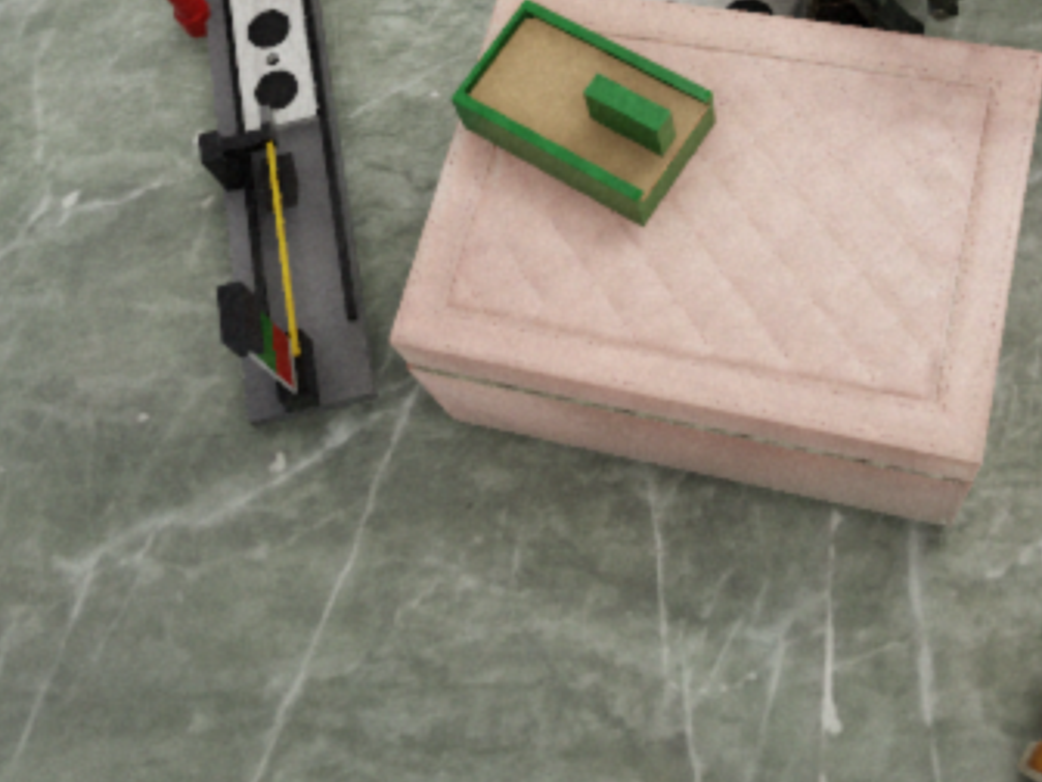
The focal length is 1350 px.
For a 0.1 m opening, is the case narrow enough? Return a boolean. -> True
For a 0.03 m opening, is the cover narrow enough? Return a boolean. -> False
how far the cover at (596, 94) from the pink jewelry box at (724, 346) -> 0.107 m
